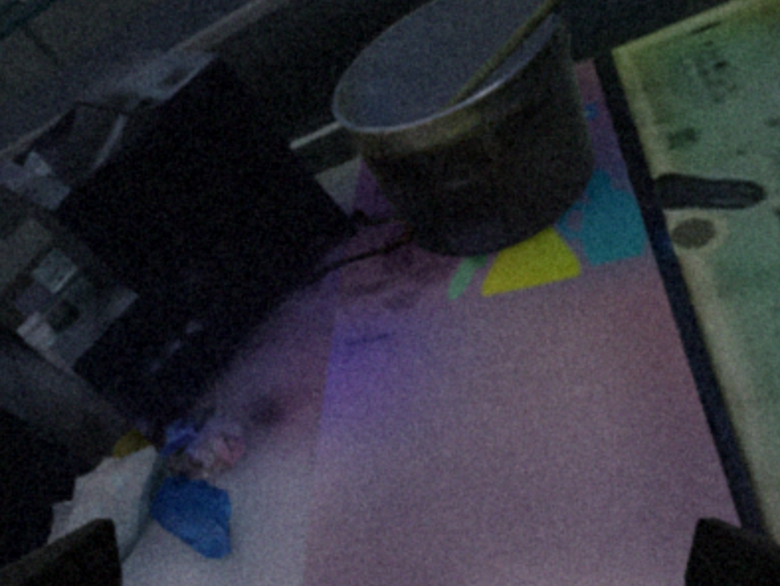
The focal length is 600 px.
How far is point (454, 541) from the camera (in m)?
0.257
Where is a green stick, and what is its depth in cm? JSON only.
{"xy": [487, 72], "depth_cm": 32.6}
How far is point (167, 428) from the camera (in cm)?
39.0
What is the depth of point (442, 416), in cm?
29.8
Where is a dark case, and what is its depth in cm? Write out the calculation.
Location: (220, 260)
Edge pixels: (33, 350), (263, 110)
Size in the image = sqrt((263 - 33)^2 + (350 - 110)^2) = 332 px
True size ≈ 20.4 cm
Depth = focal length * true size / size in the image = 600 * 20.4 / 332 = 36.9 cm
